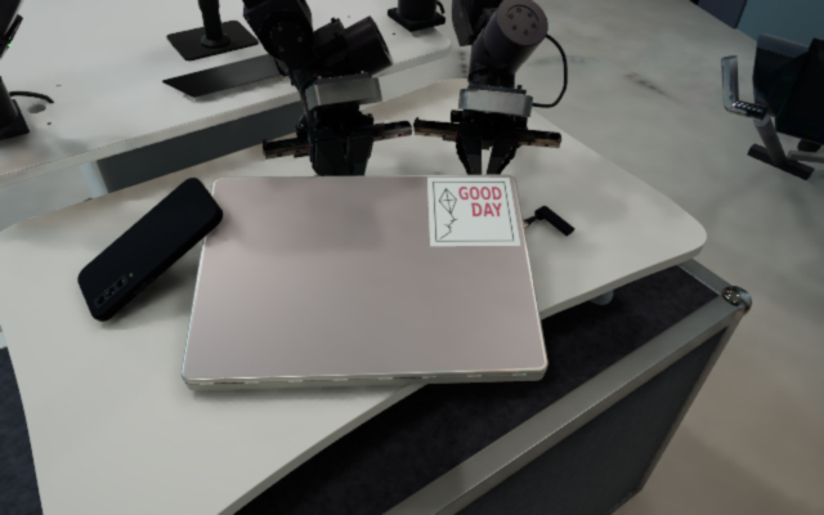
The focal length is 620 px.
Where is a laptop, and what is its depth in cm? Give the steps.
Position in the image: (292, 260)
Opposite edges: (195, 284), (532, 274)
Size in the image = sqrt((532 - 195)**2 + (284 - 274)**2) = 337 px
Real size ~ 32.4 cm
Depth = focal length * real size / size in the image = 620 * 32.4 / 337 = 59.6 cm
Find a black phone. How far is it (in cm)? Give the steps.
Position in the image: (140, 255)
Opposite edges: (86, 302), (210, 194)
Size in the image = sqrt((210 - 86)**2 + (302 - 194)**2) = 164 px
Real size ~ 16.2 cm
Depth = focal length * real size / size in the image = 620 * 16.2 / 164 = 61.2 cm
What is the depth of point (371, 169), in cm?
81.0
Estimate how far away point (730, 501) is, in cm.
120.6
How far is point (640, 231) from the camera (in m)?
0.730
